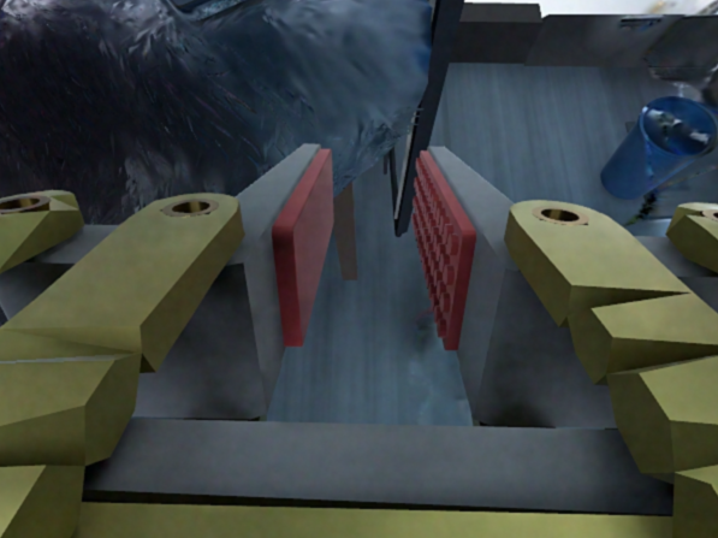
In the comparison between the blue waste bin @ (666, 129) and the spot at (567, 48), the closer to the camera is the blue waste bin @ (666, 129).
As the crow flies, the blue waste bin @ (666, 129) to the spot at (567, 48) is 14.4 inches.
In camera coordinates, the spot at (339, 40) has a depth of 8.8 inches.
